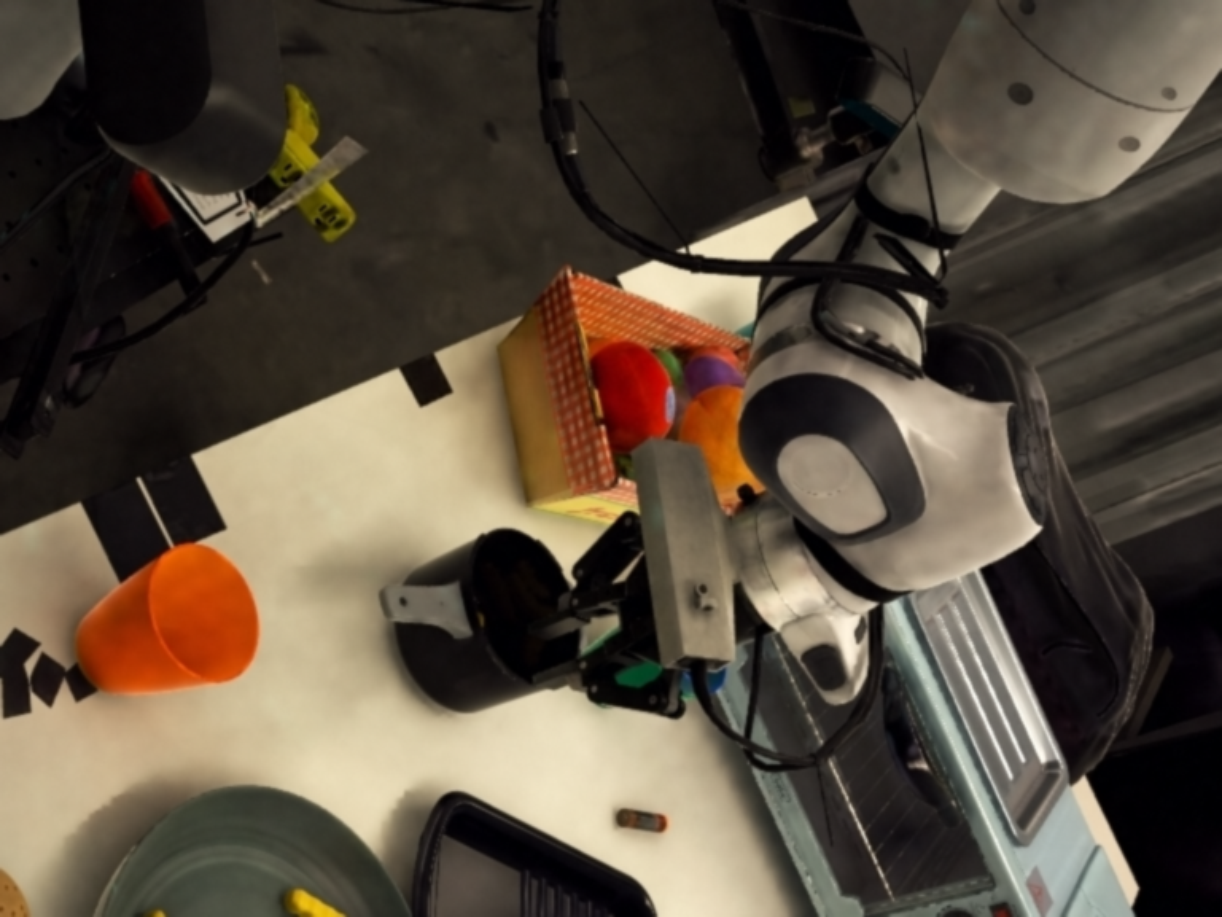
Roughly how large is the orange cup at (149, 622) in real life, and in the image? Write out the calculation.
Real size ~ 9.8 cm
Edges: (75, 638), (254, 602)
Size in the image = sqrt((254 - 75)**2 + (638 - 602)**2) = 183 px
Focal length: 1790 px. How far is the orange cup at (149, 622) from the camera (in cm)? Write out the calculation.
Depth = focal length * real size / size in the image = 1790 * 9.8 / 183 = 95.9 cm
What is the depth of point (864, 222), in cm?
97.7
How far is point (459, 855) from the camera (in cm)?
117.8
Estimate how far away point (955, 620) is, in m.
1.47
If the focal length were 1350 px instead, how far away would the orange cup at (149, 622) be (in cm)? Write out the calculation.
Depth = focal length * real size / size in the image = 1350 * 9.8 / 183 = 72.3 cm
